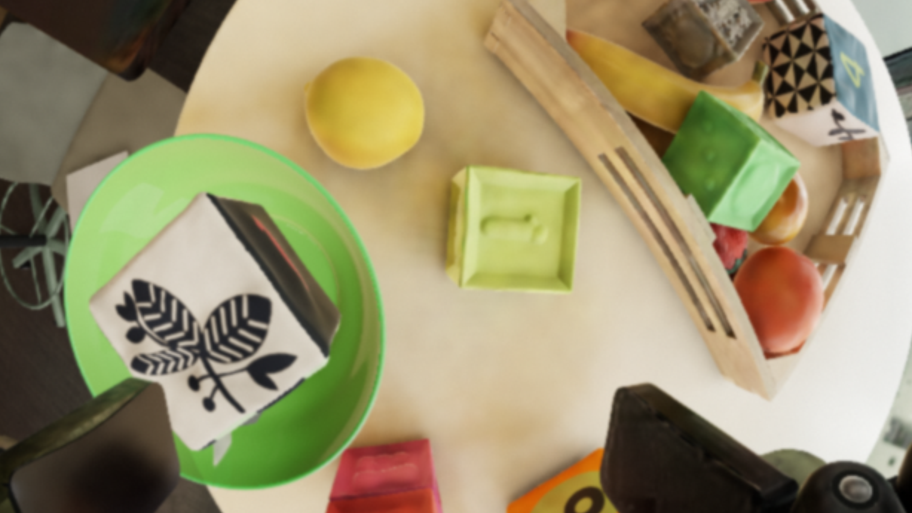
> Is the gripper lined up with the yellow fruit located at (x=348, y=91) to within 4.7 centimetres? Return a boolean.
False
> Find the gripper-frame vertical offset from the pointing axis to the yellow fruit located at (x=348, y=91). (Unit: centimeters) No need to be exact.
Up 10 centimetres
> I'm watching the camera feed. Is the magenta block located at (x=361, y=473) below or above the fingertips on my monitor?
Below
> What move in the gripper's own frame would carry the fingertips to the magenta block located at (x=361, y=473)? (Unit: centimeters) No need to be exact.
Left 2 centimetres, then down 10 centimetres, then forward 12 centimetres
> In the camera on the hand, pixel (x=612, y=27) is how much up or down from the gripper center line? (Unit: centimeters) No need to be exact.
Up 17 centimetres
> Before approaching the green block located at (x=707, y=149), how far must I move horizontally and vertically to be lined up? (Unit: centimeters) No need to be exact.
Right 17 centimetres, then up 8 centimetres
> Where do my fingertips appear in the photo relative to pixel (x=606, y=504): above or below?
Above
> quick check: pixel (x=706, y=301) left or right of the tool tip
Right
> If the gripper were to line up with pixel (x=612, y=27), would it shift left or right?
Right
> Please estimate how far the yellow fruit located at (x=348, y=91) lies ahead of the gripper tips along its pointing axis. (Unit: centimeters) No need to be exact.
Around 11 centimetres
